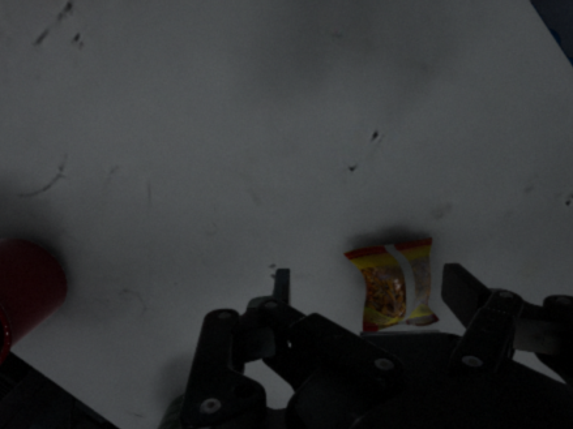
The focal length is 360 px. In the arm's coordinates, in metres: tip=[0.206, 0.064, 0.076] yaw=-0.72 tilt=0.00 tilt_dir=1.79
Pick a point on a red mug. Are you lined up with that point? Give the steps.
Red mug: pixel (24, 281)
Going straight down, the gripper lands at: (335, 212)
Offset right in the image ≈ -0.275 m
Offset up in the image ≈ -0.037 m
Image right, in the arm's axes = (cos(yaw), sin(yaw)) = (cos(-0.72), sin(-0.72)) = (0.752, -0.659)
Image up, in the arm's axes = (-sin(yaw), cos(yaw)) = (0.659, 0.752)
Move = offset right × image right + offset up × image up = -0.275 × (0.752, -0.659) + (-0.037) × (0.659, 0.752) = (-0.231, 0.153) m
Target = tip + move = (0.206, 0.064) + (-0.231, 0.153) = (-0.025, 0.217) m
Distance to move = √((-0.231)² + 0.153²) = 0.277 m
Lined up (within 0.02 m)? 0.277 ≥ 0.02, so no
